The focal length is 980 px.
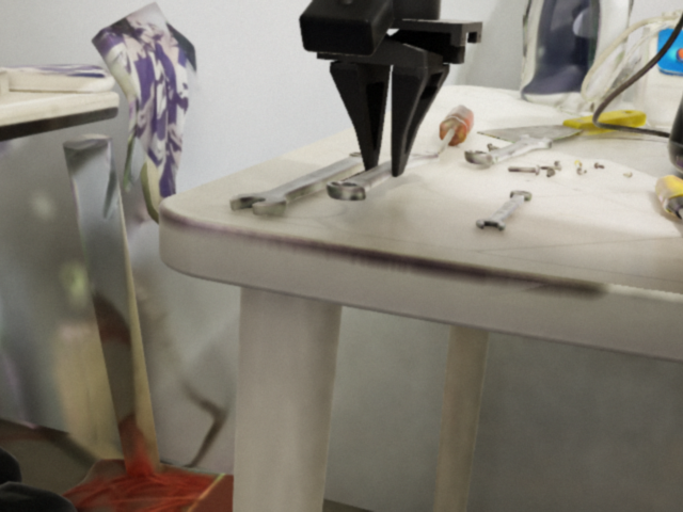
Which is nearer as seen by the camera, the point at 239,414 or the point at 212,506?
the point at 239,414

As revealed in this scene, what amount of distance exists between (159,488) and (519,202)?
1023mm

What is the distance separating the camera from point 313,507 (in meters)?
0.65

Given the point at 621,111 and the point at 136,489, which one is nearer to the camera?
the point at 621,111

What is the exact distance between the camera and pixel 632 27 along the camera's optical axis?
3.590 feet

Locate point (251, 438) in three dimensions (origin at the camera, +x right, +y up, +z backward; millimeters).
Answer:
(-58, -117, -629)

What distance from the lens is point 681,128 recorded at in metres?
0.79

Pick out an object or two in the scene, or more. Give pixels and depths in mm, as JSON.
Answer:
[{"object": "long silver wrench", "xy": [346, 166], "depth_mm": 715}, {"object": "yellow screwdriver", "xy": [679, 196], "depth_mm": 660}, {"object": "small silver wrench", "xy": [508, 207], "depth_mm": 635}, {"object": "cream power cord", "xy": [672, 18], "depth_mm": 1095}]

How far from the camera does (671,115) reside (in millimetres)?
1048

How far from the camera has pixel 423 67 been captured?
23.44 inches

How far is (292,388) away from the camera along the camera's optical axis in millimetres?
611

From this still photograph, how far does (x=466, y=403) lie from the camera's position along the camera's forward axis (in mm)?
1326

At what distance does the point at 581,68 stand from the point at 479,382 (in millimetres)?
437

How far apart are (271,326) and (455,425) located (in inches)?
30.92

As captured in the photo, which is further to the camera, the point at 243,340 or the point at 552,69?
the point at 552,69

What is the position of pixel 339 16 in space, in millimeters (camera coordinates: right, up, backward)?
(-1, 128, -527)

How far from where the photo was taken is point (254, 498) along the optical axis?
2.095 ft

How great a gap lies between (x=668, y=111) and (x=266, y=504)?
65.2 centimetres
